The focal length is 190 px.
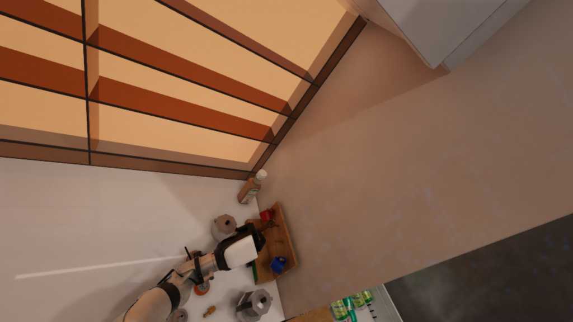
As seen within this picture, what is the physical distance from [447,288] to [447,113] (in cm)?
113.8

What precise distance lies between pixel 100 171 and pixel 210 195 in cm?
36.6

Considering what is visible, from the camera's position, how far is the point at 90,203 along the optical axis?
58.4cm

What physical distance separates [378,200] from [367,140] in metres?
0.157

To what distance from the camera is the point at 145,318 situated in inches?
12.80

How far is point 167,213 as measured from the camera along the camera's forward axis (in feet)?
2.233

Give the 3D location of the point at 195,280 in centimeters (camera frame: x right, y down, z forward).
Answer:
(-23.3, 30.6, 49.8)

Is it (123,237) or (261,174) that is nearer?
(123,237)

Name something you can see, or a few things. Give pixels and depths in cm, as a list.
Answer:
- brown bottle (242, 195): 84.5 cm
- small jug (254, 302): 53.7 cm
- large jug (220, 231): 67.0 cm

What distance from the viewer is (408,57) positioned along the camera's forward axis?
1.510 ft

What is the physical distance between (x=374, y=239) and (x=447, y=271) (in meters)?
0.957

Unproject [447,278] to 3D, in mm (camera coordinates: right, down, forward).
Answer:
(857, 624, 1034)

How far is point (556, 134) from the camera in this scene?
0.912ft

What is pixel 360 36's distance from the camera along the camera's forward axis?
58.6cm

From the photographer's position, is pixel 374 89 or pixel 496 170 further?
pixel 374 89

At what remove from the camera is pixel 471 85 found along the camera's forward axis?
14.19 inches

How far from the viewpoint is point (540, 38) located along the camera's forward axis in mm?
303

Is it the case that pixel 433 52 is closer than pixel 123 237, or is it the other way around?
pixel 433 52
